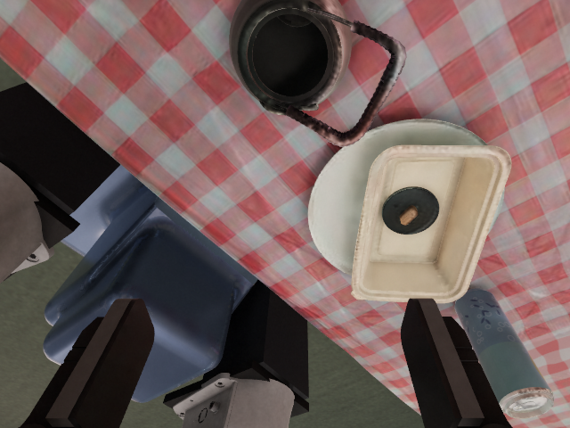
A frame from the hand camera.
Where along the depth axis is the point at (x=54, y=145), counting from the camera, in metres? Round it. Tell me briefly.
Somewhere near 0.42 metres.
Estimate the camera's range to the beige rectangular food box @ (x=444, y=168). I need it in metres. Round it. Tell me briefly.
The depth is 0.33 metres.
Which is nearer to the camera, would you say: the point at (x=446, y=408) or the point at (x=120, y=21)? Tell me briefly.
That's the point at (x=446, y=408).
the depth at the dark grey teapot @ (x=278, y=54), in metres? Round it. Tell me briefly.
Maybe 0.29 metres.
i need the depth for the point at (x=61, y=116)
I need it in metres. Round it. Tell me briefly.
0.45 metres or so.
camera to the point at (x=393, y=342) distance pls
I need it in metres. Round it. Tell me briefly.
It's about 0.52 metres away.
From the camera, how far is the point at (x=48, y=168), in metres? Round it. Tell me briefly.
It's roughly 0.40 metres from the lens.
